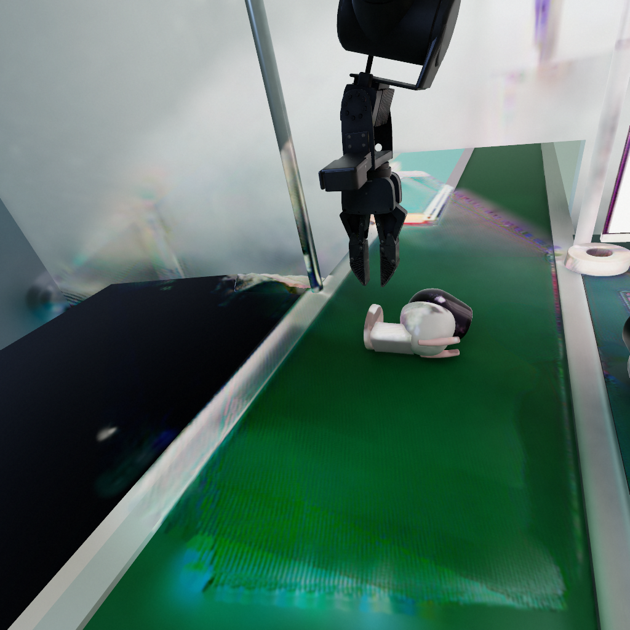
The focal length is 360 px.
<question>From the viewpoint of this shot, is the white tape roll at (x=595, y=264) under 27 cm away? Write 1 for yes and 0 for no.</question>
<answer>0</answer>
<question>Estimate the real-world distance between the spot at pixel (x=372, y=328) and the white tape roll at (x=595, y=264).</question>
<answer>That's roughly 44.9 cm.</answer>
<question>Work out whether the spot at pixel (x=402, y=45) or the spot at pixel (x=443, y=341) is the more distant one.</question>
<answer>My answer is the spot at pixel (x=443, y=341).</answer>
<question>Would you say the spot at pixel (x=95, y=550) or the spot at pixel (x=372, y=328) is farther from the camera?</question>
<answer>The more distant is the spot at pixel (x=372, y=328).</answer>
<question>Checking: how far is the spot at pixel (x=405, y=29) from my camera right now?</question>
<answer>About 38.9 cm from the camera.</answer>
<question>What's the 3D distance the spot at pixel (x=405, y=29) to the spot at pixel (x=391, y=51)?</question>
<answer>I'd say 2.9 cm.</answer>
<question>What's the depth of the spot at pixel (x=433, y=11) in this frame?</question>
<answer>About 37.3 cm.</answer>
